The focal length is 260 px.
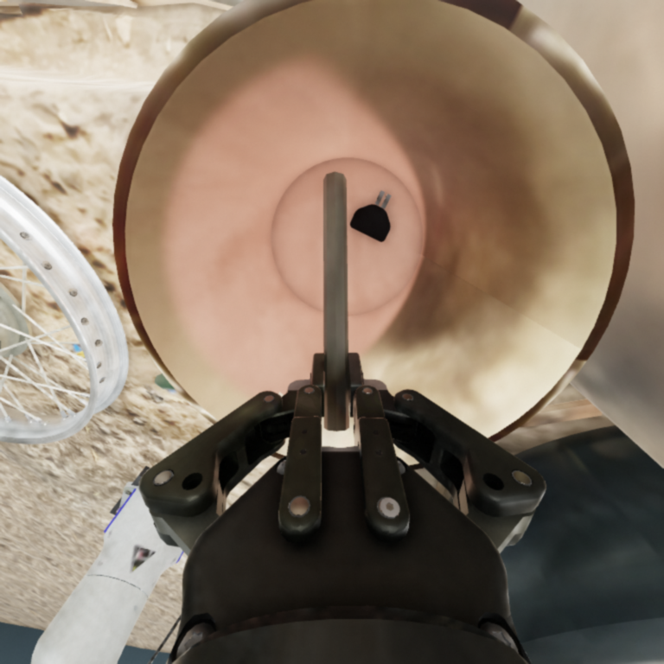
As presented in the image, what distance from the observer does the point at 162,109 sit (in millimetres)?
85

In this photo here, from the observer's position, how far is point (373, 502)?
7.3 centimetres

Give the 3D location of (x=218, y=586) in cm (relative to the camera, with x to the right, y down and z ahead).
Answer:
(-2.7, 6.0, 6.1)

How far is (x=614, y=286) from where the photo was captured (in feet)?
0.320

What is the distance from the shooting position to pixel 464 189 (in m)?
0.164

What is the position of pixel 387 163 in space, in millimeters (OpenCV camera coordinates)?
(49, -149, 231)

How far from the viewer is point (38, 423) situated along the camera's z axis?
1.433 feet

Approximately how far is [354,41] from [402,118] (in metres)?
0.064

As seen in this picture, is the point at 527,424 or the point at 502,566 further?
the point at 527,424

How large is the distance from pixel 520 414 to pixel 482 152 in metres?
0.129

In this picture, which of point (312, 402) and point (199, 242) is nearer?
point (312, 402)

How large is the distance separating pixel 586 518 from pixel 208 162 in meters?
0.472

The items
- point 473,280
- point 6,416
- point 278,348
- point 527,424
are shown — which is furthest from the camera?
point 6,416

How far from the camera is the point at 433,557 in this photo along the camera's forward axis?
2.62 inches

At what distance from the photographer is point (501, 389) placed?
0.145 meters

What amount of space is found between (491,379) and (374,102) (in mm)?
161

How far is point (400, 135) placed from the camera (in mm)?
163
